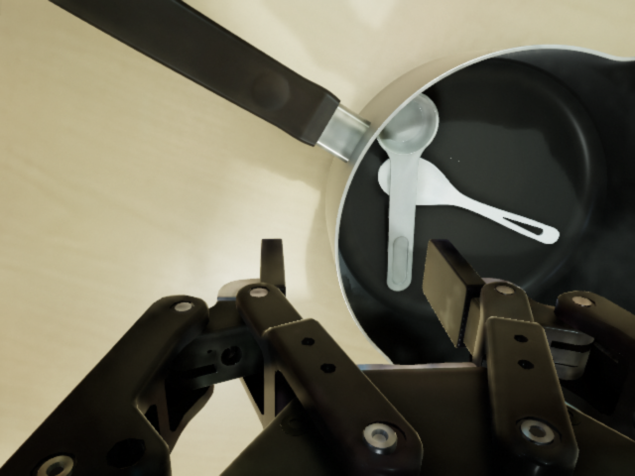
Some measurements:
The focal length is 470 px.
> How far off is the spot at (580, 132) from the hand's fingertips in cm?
The gap is 24.3 cm.
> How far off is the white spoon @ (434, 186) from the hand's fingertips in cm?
The gap is 18.1 cm.
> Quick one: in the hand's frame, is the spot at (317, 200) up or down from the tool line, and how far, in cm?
Move the gripper 3.2 cm down.
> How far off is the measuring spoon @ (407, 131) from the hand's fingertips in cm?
The gap is 17.4 cm.
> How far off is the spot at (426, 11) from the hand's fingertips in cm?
The gap is 20.6 cm.
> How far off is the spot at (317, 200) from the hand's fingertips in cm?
The gap is 17.1 cm.
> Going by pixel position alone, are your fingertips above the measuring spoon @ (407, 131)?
No.
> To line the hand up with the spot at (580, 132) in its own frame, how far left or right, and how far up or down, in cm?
Shift 18.5 cm right and 1.7 cm up.
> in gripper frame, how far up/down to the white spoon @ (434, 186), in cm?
Shift 2.1 cm down.
